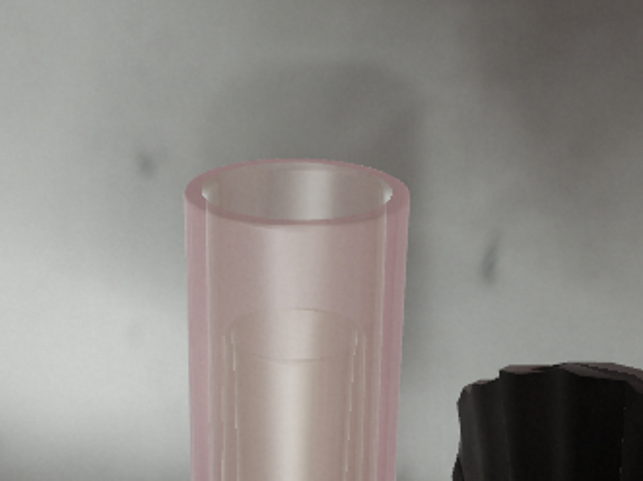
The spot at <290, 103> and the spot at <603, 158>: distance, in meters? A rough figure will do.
about 0.02 meters
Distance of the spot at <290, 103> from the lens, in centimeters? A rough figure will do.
about 11 centimeters
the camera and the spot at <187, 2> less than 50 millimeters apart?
no
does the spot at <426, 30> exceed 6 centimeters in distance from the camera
yes
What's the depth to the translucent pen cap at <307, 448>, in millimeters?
about 99 millimeters
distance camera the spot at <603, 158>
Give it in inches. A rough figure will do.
about 4 inches
